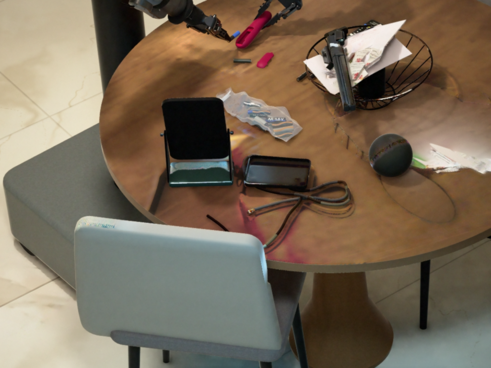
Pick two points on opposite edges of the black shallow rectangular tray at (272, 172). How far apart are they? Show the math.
Actual size ≈ 14.9 cm
Opposite edges: (246, 170), (309, 175)
Size in the image = √((309 − 246)² + (175 − 170)²) = 63 px
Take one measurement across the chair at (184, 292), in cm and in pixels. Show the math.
Actual size ≈ 56.0 cm
Opposite edges: (76, 292), (301, 292)
Size in the image = 301 − 76 = 225 px
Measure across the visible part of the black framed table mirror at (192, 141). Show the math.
Actual size ≈ 15.2 cm
Opposite edges: (164, 142), (230, 141)
Size in the image = √((230 − 164)² + (142 − 141)²) = 66 px
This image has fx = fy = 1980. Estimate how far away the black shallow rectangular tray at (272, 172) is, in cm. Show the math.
Depth = focal length × actual size ÷ size in the image = 1980 × 14.9 ÷ 63 = 468.3 cm
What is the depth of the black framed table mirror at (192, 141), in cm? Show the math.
Depth = focal length × actual size ÷ size in the image = 1980 × 15.2 ÷ 66 = 456.0 cm
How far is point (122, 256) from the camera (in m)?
4.42
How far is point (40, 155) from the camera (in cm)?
559.1
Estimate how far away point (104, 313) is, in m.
4.67
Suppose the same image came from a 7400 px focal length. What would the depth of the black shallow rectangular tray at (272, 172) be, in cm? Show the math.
Depth = focal length × actual size ÷ size in the image = 7400 × 14.9 ÷ 63 = 1750.2 cm
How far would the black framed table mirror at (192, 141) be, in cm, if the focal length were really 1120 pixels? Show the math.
Depth = focal length × actual size ÷ size in the image = 1120 × 15.2 ÷ 66 = 257.9 cm
